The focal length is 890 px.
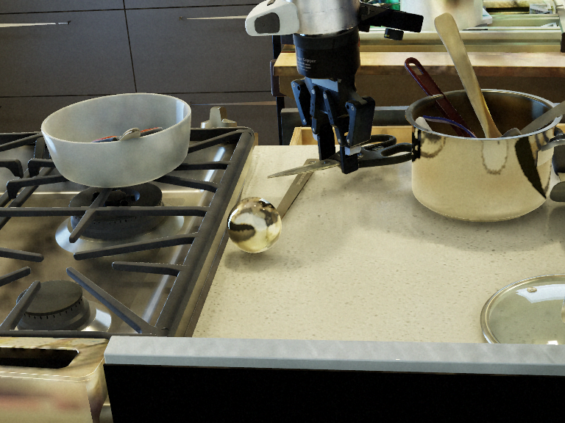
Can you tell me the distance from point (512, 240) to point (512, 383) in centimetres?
38.8

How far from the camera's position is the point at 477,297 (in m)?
0.86

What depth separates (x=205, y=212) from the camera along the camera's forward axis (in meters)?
0.96

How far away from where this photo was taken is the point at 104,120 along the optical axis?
1.14 m

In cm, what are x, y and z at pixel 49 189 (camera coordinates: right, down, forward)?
(-32.0, -3.1, 122.4)

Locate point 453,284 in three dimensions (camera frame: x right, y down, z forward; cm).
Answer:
(16.8, 7.2, 88.0)

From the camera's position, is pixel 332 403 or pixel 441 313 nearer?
pixel 332 403

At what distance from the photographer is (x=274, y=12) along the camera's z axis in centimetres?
100.0

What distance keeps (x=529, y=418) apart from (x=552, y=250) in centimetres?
36.4

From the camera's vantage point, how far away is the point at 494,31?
63.95 inches

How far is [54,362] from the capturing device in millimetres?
738

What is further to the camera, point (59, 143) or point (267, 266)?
point (59, 143)

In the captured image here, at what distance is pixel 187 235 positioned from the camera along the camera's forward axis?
2.974ft

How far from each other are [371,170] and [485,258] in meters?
0.26

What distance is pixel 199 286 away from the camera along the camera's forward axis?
0.89 metres

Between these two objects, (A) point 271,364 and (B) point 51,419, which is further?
(B) point 51,419

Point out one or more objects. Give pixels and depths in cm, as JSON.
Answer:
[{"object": "bowl", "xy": [162, 154], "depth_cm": 101.5}, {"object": "steel ladle", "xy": [247, 218], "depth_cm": 92.7}, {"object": "black turner spatula", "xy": [563, 170], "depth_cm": 108.0}, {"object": "red handled spatula", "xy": [425, 86], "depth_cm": 108.1}]

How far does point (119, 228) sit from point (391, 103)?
2.463 feet
